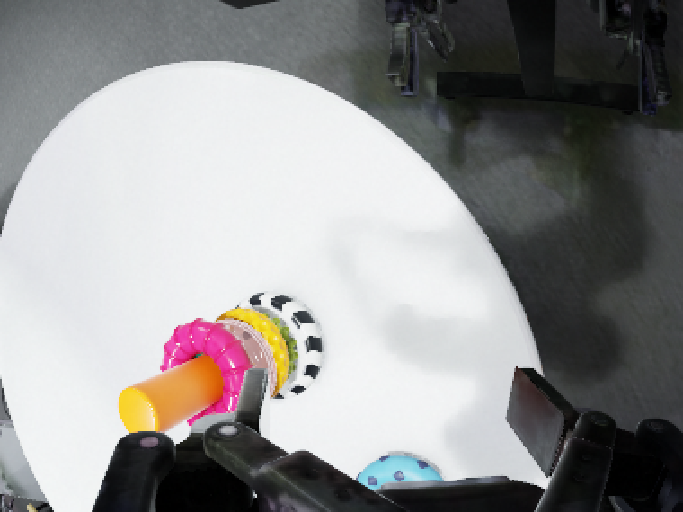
Depth estimate for the stacking toy post near x=177, y=399, please. (in millimeters)
Looks like 299 mm.
Depth estimate for the spot at pixel x=117, y=388, please. (in millimeters)
Looks like 574 mm.
Depth estimate for the spot at pixel x=277, y=15, please. (in millimeters)
Looks like 1602 mm.
Depth estimate for the spot at pixel x=674, y=160, please. (in millimeters)
Looks like 1157 mm.
Depth estimate for the spot at pixel x=230, y=433, please. (in millimeters)
Looks like 104 mm.
Depth estimate for the spot at pixel x=457, y=446, please. (in millimeters)
Looks like 399 mm.
From the spot at pixel x=277, y=15, how far is the stacking toy post near x=177, y=399? (in millimeters)
That's roughly 1632 mm.
